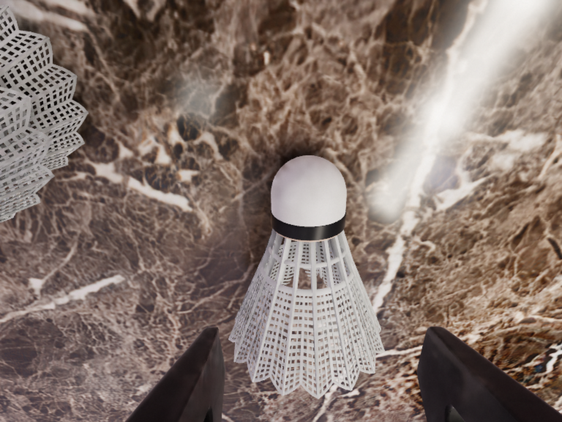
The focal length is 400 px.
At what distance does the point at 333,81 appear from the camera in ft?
0.429

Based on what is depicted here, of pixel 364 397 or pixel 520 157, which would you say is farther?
pixel 364 397

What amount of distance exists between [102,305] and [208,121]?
116 millimetres

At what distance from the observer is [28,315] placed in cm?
20.4

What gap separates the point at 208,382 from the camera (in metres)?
0.071

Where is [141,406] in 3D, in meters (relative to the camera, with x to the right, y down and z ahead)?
(-0.019, 0.027, 0.056)

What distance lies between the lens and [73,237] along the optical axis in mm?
172

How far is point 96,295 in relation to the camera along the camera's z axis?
195 mm

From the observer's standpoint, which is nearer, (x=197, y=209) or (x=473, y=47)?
(x=473, y=47)

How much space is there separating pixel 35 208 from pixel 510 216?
19.3 cm

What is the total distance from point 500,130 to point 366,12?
0.064 meters

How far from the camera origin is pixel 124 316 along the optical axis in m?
0.204

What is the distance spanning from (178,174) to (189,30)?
52 mm

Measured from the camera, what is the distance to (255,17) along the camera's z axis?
0.390 ft

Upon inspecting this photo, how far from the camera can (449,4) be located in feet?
0.383

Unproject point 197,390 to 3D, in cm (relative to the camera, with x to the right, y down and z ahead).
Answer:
(-1.3, 2.8, 6.3)

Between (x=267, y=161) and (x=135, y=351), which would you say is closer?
(x=267, y=161)
